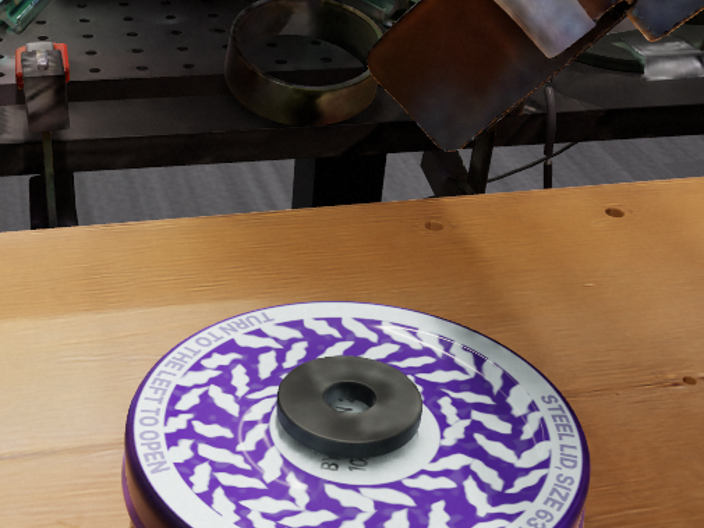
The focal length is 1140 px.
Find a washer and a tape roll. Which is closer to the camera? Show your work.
Washer: pixel (389, 417), depth ≈ 15.6 cm
Tape roll: pixel (247, 84), depth ≈ 58.5 cm
Compare the depths: 15.6 < 58.5
Closer to the camera: washer
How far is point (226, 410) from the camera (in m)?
0.165
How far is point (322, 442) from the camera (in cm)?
15.3
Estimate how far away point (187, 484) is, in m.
0.150
